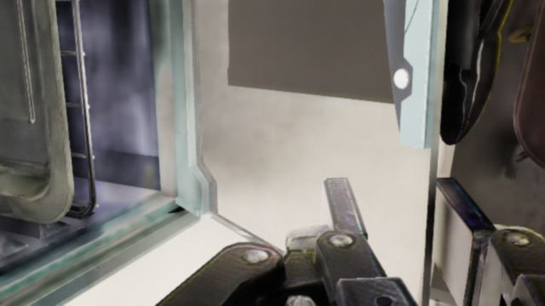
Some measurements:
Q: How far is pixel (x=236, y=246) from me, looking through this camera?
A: Roughly 0.128 m from the viewpoint.
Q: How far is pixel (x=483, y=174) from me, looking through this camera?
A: Roughly 1.023 m from the viewpoint.
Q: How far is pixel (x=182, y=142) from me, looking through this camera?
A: Roughly 0.274 m from the viewpoint.
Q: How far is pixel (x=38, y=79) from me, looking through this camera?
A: Roughly 0.237 m from the viewpoint.
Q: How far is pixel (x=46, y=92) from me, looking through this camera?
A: Roughly 0.221 m from the viewpoint.
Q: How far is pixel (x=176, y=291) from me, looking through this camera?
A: Roughly 0.112 m from the viewpoint.
